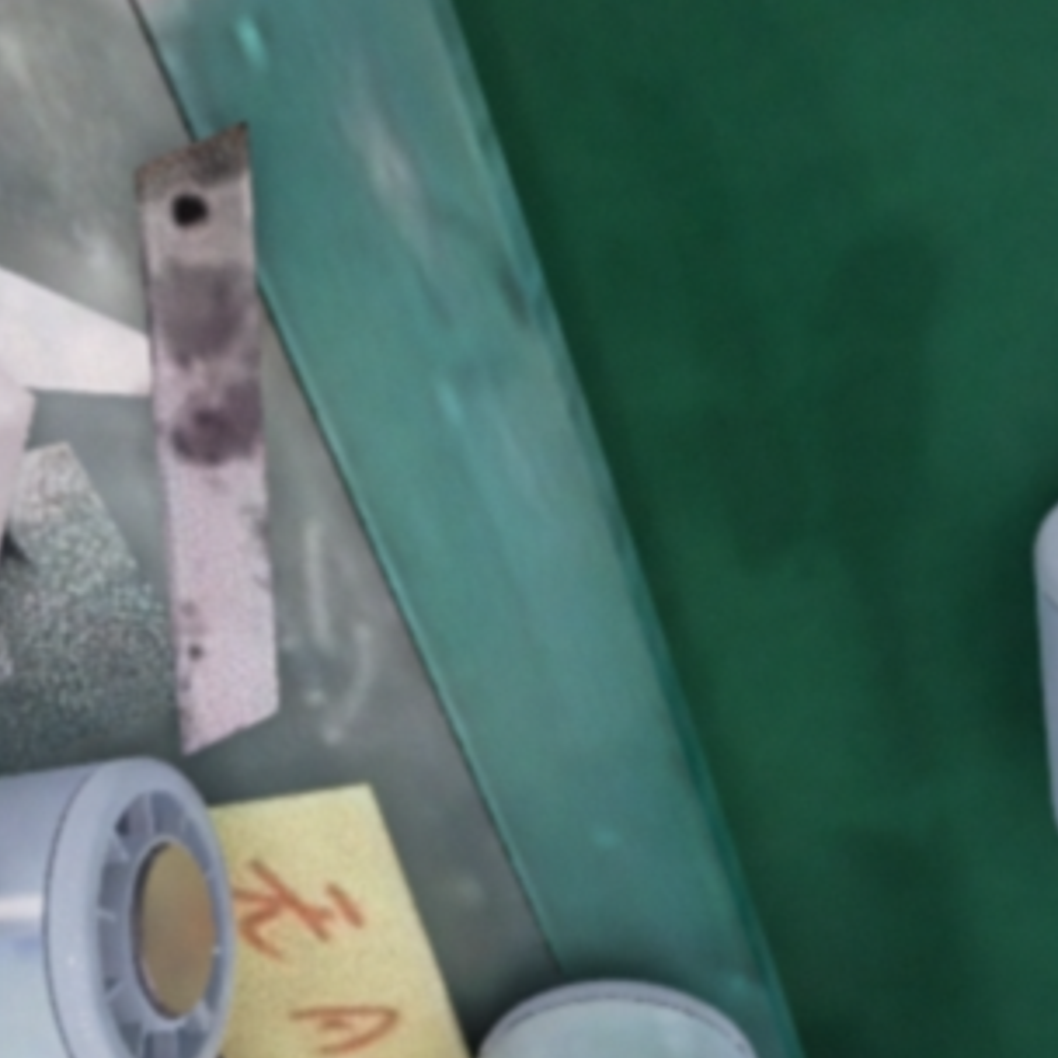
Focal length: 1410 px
The length of the long flat strip at (x=200, y=238) is what? Round it. Reply in plain English. At full length, the long flat strip at (x=200, y=238) measures close to 0.10 m.
From where this photo was taken, how far away is the long flat strip at (x=200, y=238)? Round it. Reply in plain English. The long flat strip at (x=200, y=238) appears at a camera distance of 0.21 m.
